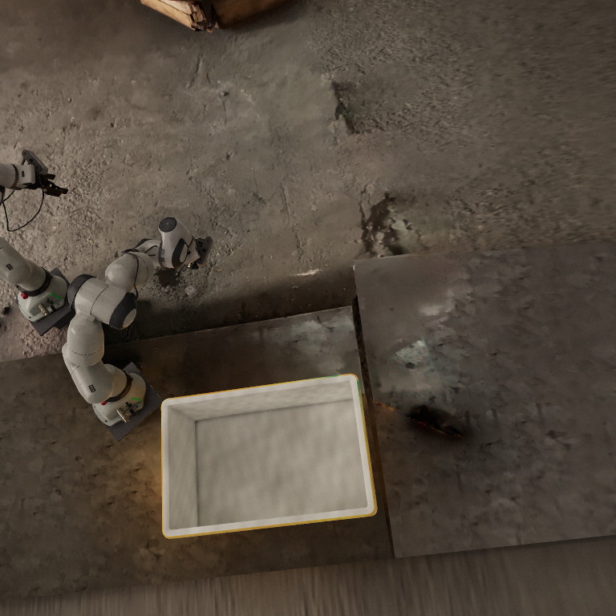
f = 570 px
- If I'm looking through this camera, how far away is the open rectangular box at [253, 485]?
- 217 cm
- Give me the range from the camera to point [46, 528].
- 227 cm
- How far is point [123, 296] from where the picture was taken?
- 174 cm
- In the actual world, point [320, 465] is how far from the open rectangular box at [253, 485]?
- 27 cm
- What's the distance from my viewpoint to point [590, 359]?
- 221 cm
- is point [320, 465] closer than 300 cm to the camera
Reply YES or NO.
- YES
- Where along the depth axis is point [185, 577], counting from the camera?
- 214 cm
- What is the direct line distance between point [46, 528] and point [200, 251]?
- 127 cm
